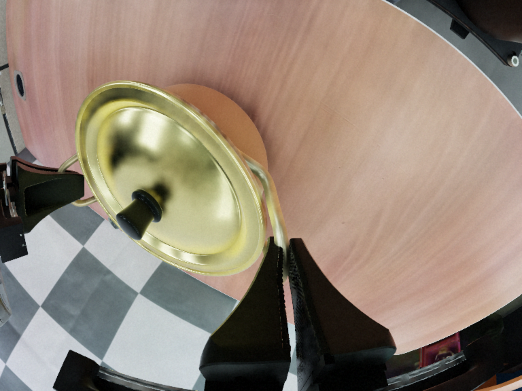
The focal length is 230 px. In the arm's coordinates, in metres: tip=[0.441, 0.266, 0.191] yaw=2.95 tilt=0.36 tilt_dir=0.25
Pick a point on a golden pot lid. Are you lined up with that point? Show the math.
Golden pot lid: pixel (176, 195)
Where the gripper would land: (311, 167)
Gap right in the image ≈ -0.070 m
Gap up in the image ≈ 0.015 m (as if seen from straight overhead; perspective puts the point's pixel below the landing spot)
Image right, in the arm's axes = (cos(yaw), sin(yaw)) = (cos(2.95), sin(2.95)) = (-0.982, 0.190)
Image up, in the arm's axes = (-sin(yaw), cos(yaw)) = (-0.190, -0.982)
Move = gap right × image right + gap up × image up = -0.070 × (-0.982, 0.190) + 0.015 × (-0.190, -0.982) = (0.066, -0.028) m
Goal = tip + move = (0.441, 0.266) + (0.066, -0.028) = (0.507, 0.238) m
Length of the move = √(0.066² + (-0.028)²) = 0.072 m
Lined up (within 0.02 m)? 0.072 ≥ 0.02, so no
